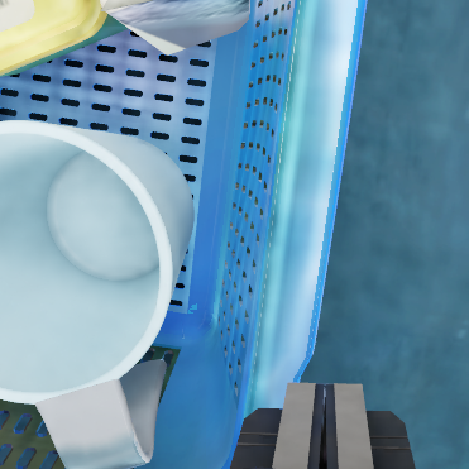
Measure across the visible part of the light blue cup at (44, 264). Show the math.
Actual size ≈ 8.1 cm
Edges: (21, 403), (67, 126)
Apparent size = √((67 − 21)² + (403 − 126)²) = 281 px
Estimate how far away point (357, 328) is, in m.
0.352
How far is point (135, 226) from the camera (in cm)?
33.9
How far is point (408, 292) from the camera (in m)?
0.349
